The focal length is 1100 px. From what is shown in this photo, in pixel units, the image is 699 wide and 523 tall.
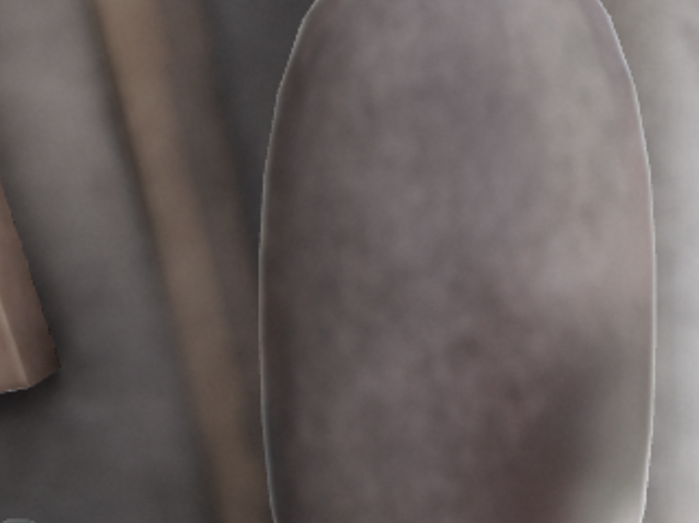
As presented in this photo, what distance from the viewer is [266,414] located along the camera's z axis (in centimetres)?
15.4

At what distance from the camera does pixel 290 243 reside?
0.15m

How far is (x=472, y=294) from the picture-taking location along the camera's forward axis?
0.462ft

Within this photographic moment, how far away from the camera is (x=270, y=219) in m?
0.15

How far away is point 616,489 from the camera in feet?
0.48

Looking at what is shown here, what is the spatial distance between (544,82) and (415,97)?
0.02 m

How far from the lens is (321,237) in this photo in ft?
0.47

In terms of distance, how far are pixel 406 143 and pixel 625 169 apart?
2.9 centimetres

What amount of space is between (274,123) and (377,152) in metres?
0.02

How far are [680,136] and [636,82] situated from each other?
1.1 cm

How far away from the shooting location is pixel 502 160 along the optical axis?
5.48 inches

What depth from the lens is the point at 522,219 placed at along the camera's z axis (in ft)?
0.46

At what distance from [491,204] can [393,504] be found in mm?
42

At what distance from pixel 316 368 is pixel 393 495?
2.0 centimetres

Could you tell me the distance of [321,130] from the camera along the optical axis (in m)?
0.14

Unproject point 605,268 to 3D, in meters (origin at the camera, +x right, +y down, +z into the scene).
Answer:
(0.033, 0.001, 0.142)

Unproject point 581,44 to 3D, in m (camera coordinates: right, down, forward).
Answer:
(0.030, -0.028, 0.141)

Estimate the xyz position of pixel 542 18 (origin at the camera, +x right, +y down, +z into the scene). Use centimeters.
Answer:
(2.5, -3.1, 14.0)
